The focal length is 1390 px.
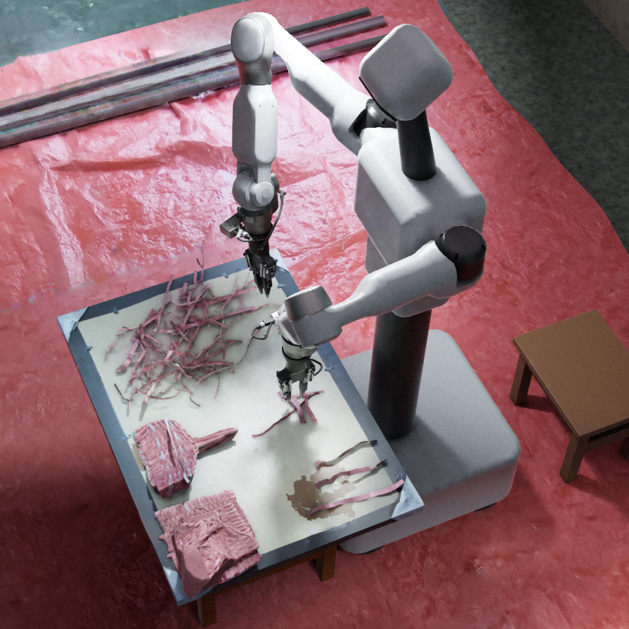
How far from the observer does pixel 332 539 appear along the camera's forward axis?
3137 mm

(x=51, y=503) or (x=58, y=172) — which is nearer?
(x=51, y=503)

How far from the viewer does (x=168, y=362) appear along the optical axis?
3.388m

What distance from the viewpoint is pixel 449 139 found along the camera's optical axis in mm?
4723

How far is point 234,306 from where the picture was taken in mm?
3560

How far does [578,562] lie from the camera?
12.174 feet

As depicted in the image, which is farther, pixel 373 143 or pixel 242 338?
pixel 242 338

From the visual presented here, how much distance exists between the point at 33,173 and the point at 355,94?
70.54 inches

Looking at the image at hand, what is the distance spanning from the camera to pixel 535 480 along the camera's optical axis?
387.1cm

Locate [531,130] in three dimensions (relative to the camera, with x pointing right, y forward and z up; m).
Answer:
(0.741, 4.761, 0.630)

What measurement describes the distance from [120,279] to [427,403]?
113.0cm

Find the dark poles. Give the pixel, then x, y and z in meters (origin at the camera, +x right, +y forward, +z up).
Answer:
(148, 82), at (-0.576, 4.824, 0.804)

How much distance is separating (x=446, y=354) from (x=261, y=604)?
2.748ft

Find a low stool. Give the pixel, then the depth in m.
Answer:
[576, 367], 3.788 m

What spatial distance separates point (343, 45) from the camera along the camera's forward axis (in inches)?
195.49

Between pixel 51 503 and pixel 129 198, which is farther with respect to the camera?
pixel 129 198

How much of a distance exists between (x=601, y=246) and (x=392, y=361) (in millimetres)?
1318

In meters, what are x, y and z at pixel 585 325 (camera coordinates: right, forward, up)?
(0.757, 3.882, -0.030)

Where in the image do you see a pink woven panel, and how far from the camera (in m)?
(185, 445), 3.256 m

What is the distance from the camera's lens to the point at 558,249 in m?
4.417
